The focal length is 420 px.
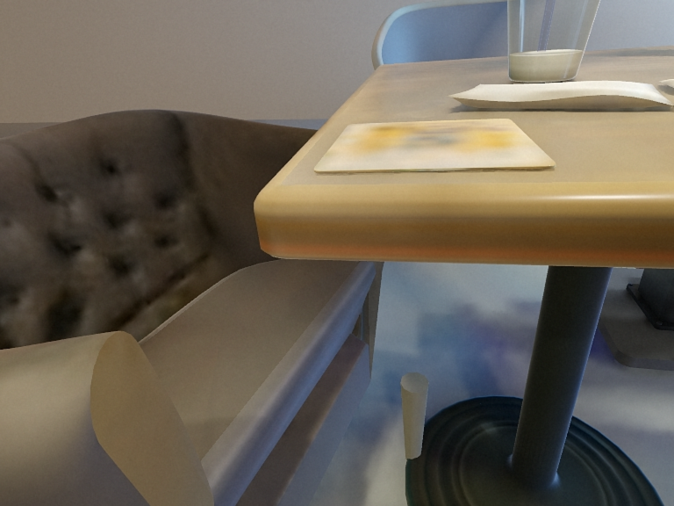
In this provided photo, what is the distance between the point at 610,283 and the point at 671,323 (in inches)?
8.33

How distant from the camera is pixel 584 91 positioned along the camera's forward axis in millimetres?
269

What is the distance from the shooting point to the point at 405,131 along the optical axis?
249mm

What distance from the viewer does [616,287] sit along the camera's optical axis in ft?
3.951

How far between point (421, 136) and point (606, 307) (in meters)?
1.146

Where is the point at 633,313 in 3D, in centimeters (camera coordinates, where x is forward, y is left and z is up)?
(109.9, -78.1, -15.9)

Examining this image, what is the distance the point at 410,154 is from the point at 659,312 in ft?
3.837

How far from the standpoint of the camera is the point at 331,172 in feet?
0.626

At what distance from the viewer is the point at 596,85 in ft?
1.010

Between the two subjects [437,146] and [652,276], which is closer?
[437,146]

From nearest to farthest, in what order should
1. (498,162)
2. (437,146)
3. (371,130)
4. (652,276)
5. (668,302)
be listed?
(498,162)
(437,146)
(371,130)
(668,302)
(652,276)

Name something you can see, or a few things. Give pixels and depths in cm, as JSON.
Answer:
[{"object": "flat rectangular packet", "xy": [441, 151], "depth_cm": 20.5}]

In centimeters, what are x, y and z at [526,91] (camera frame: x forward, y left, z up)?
(29.2, -13.3, 11.3)

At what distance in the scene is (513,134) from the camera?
0.223 m

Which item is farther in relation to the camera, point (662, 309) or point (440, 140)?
point (662, 309)

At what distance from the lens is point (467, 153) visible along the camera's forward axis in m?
0.199

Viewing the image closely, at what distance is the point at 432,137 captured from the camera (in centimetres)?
23.1

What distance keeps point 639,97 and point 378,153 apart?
176mm
